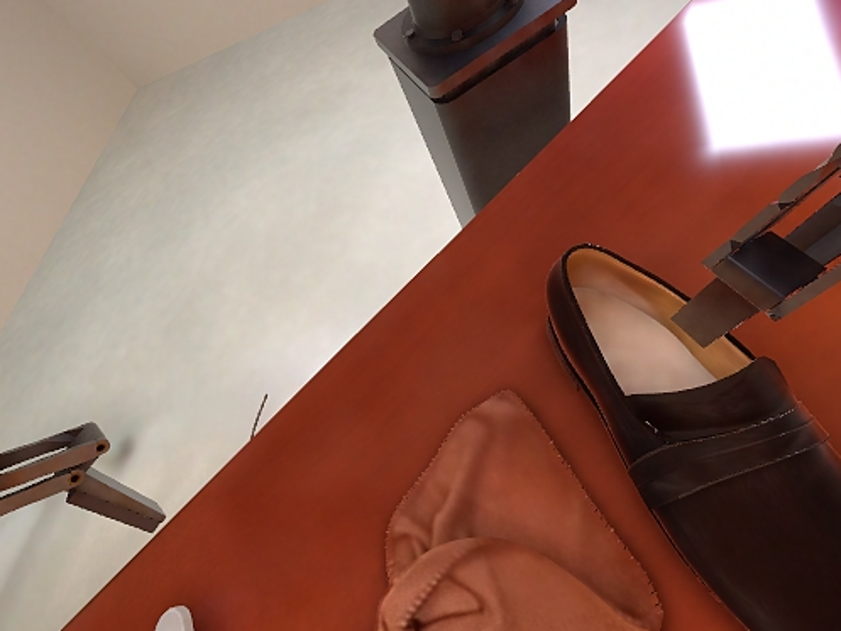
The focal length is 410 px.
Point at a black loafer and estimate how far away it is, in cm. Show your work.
Pixel: (708, 469)
Endpoints: (664, 534), (812, 416)
Apparent size = √((812 - 664)² + (534 - 416)²) = 189 px
Physical size ≈ 9.9 cm
Depth = focal length × physical size / apparent size = 410 × 9.9 / 189 = 21.5 cm
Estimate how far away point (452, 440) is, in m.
0.32
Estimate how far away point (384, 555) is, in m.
0.30
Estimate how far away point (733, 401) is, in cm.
19.8
